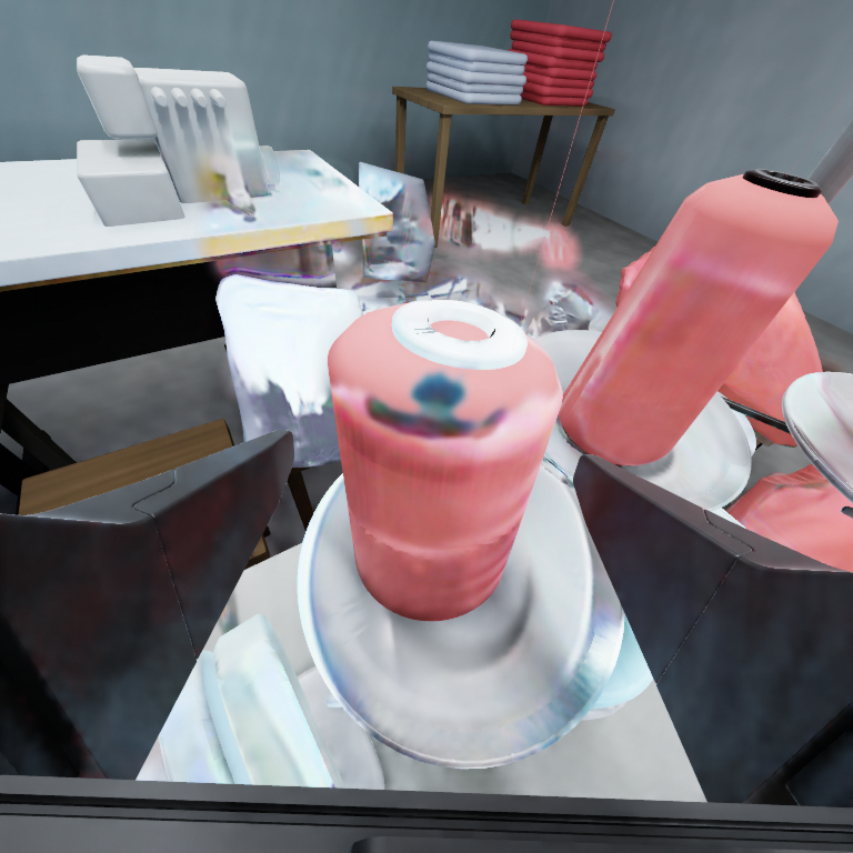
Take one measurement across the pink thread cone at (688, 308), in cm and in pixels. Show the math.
Physical size ≈ 5.6 cm
Opposite edges: (640, 271), (746, 353)
Apparent size = √((746 - 640)² + (353 - 271)²) = 134 px
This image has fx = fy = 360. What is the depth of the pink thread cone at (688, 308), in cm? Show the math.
Depth = focal length × physical size / apparent size = 360 × 5.6 / 134 = 15.0 cm
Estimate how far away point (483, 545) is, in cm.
11.1
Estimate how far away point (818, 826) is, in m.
0.039
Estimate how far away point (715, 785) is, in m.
0.064
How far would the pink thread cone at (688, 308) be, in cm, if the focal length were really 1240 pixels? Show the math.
Depth = focal length × physical size / apparent size = 1240 × 5.6 / 134 = 51.8 cm
